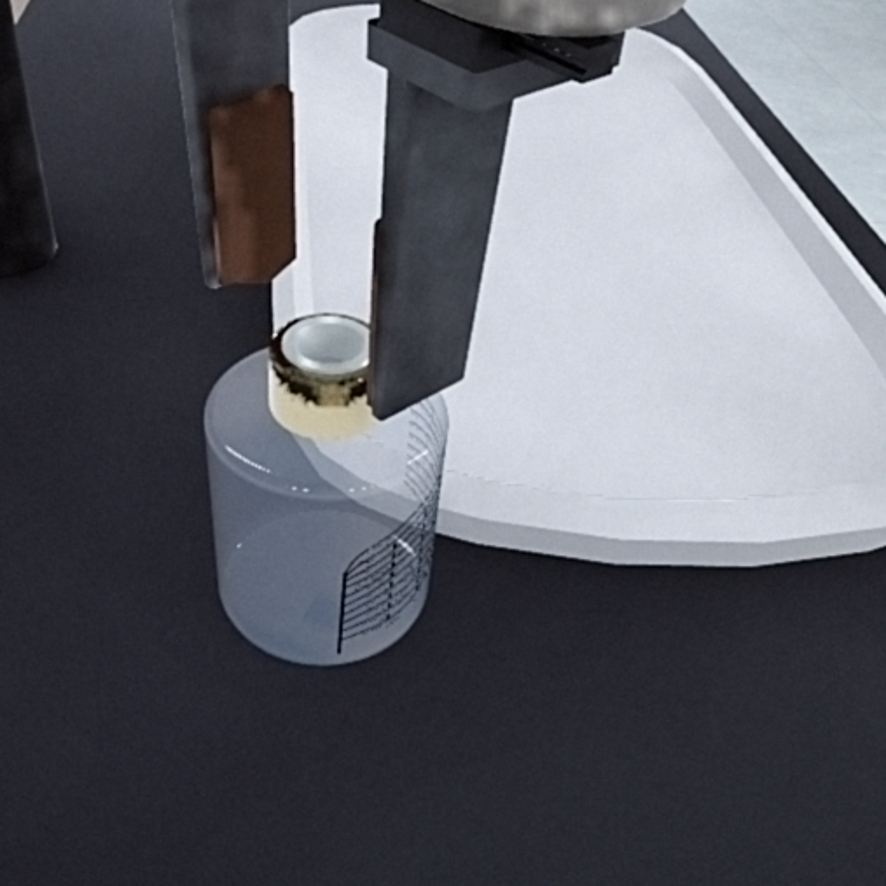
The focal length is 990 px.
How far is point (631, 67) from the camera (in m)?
0.68
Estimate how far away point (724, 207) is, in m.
0.53
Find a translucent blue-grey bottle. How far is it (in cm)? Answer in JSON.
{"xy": [283, 528], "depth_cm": 25.5}
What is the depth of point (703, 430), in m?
0.39
